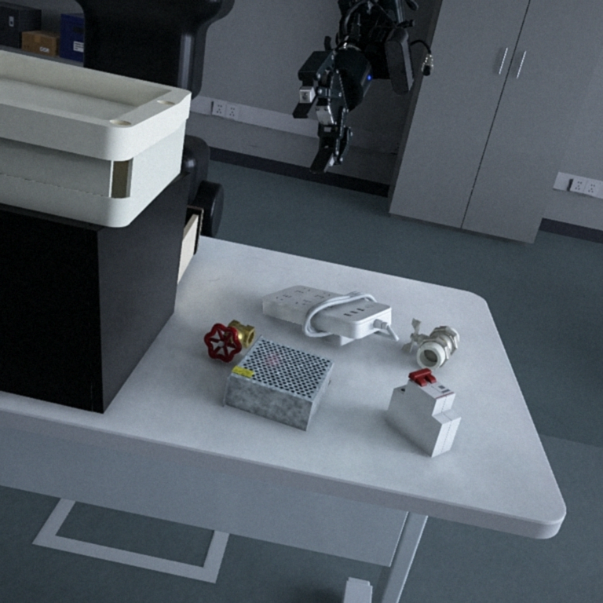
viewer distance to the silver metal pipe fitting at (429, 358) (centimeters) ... 96.1
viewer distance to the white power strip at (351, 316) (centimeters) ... 90.5
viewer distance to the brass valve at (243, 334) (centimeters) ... 89.7
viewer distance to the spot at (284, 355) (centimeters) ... 83.1
